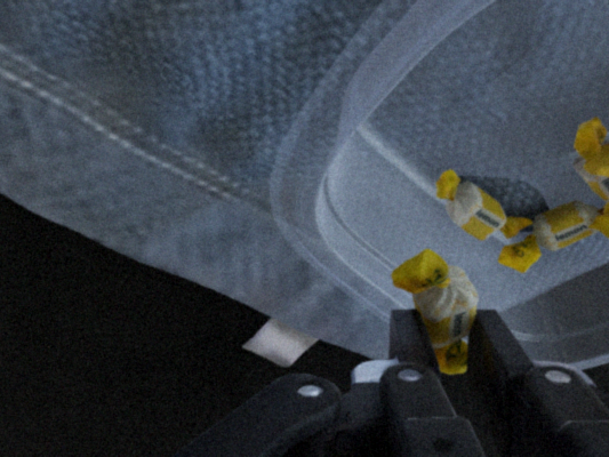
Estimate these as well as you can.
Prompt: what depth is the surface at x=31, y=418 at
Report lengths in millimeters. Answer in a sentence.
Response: The surface at x=31, y=418 sits about 427 millimeters away.

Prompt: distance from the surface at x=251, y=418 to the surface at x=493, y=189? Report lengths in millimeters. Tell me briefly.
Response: Best guess: 167 millimeters.

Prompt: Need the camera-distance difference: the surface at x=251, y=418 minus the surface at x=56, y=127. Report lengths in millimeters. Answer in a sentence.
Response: Depth difference is -123 millimeters.

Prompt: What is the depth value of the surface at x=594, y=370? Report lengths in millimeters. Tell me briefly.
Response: 362 millimeters, roughly.

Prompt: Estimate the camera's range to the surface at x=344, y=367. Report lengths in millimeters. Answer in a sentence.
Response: That's 366 millimeters.

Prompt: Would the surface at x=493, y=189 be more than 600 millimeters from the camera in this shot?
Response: No.

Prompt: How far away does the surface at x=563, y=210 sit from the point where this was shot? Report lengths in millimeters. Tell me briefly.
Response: 240 millimeters.

